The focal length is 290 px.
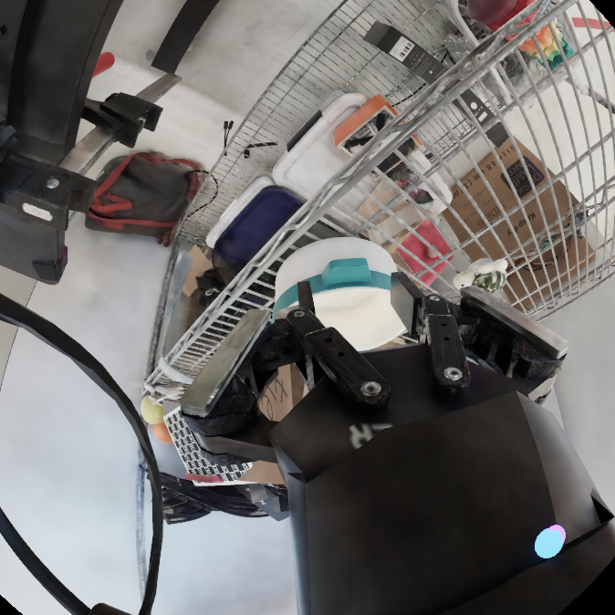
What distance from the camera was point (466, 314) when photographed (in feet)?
0.400

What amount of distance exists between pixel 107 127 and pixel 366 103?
0.513 meters

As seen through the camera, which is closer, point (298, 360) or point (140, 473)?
point (298, 360)

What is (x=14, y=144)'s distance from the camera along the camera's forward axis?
0.062 metres

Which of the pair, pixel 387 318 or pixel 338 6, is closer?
pixel 387 318

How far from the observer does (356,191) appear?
0.687 meters

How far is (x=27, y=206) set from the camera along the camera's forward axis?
8.2 cm

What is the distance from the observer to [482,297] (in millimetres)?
114

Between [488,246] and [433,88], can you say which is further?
[488,246]

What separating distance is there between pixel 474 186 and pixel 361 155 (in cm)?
102.1

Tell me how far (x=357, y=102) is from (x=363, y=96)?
0.77 inches

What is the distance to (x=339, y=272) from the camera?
0.637 feet

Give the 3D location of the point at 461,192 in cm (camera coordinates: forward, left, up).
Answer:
(98.1, -62.4, 44.8)

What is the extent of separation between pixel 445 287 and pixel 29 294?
1703 mm

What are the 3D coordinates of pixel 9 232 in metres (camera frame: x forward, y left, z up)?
(0.137, 0.240, 0.057)

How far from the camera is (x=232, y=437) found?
0.078m

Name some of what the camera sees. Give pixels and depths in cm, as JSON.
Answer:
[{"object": "long black box", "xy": [390, 36], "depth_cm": 38.1}, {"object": "rucksack", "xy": [156, 206], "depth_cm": 83.3}, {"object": "black ribbed device handle", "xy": [0, 148], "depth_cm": 5.5}]

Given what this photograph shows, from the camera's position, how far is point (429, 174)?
0.191 meters
